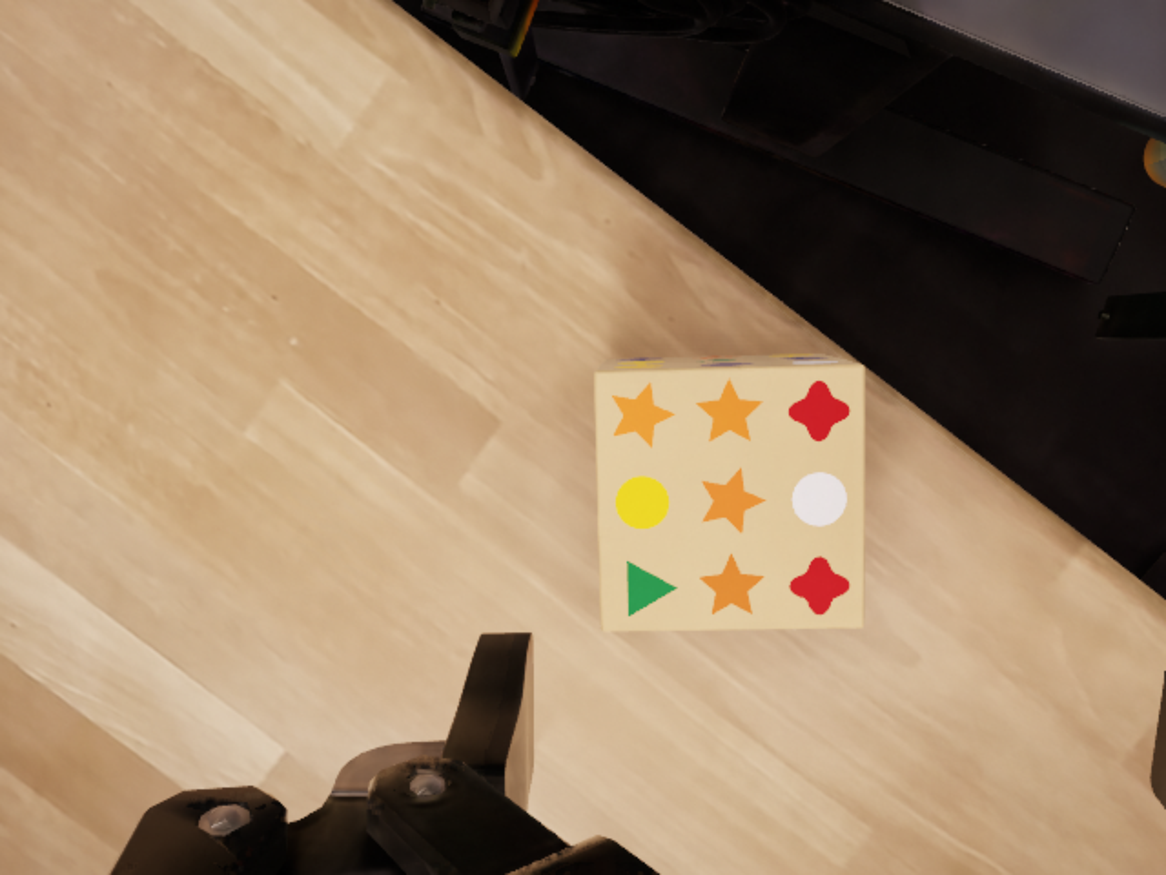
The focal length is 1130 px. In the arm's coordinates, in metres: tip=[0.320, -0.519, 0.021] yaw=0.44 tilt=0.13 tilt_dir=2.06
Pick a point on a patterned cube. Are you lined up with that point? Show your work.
Patterned cube: at (778, 465)
Where the gripper would land: (768, 557)
Offset right in the image ≈ 0.002 m
Offset up in the image ≈ 0.020 m
Image right, in the arm's axes = (cos(yaw), sin(yaw)) = (cos(0.44), sin(0.44)) = (0.905, 0.426)
Image up, in the arm's axes = (-sin(yaw), cos(yaw)) = (-0.426, 0.905)
Move = offset right * image right + offset up * image up = 0.002 * (0.905, 0.426) + 0.020 * (-0.426, 0.905) = (-0.007, 0.019) m
Goal = tip + move = (0.320, -0.519) + (-0.007, 0.019) = (0.313, -0.500) m
Length of the move = sqrt((-0.007)^2 + 0.019^2) = 0.02025 m
Lined up (within 0.02 m)? 0.02025 >= 0.02, so no
